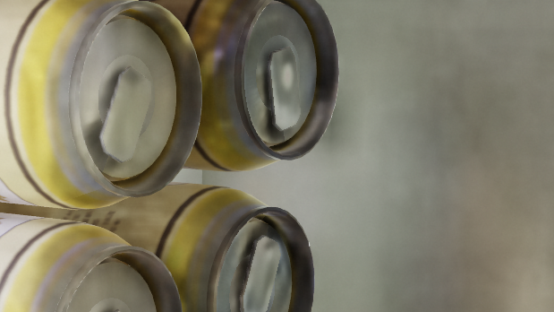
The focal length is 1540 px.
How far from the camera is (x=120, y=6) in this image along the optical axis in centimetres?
42.5

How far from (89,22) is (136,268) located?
0.247ft

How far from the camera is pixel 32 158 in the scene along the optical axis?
42.2 cm

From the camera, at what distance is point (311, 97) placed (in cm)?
51.4

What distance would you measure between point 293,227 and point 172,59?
0.256ft

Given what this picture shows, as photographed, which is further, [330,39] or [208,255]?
[330,39]

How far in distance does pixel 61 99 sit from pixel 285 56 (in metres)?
0.103

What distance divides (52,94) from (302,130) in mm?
121

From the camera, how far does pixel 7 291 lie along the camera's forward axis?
0.420 m

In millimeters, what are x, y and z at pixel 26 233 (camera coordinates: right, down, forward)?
(-71, 22, 435)

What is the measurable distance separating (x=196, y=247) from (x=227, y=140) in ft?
0.118

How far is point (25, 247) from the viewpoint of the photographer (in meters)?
0.429

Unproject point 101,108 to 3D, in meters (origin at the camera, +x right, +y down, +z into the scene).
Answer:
(-0.049, -0.013, 0.429)

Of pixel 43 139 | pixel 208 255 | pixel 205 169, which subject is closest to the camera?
pixel 43 139

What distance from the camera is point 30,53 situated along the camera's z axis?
1.373ft

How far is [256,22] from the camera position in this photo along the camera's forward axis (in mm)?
487

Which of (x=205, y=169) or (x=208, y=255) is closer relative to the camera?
(x=208, y=255)

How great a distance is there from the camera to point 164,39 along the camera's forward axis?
453 millimetres

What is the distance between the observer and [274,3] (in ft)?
1.624

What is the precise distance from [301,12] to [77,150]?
0.121 m

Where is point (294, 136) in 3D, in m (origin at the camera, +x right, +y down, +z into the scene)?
(0.006, -0.006, 0.512)

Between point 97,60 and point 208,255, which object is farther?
point 208,255

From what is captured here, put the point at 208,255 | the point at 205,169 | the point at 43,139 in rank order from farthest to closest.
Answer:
1. the point at 205,169
2. the point at 208,255
3. the point at 43,139
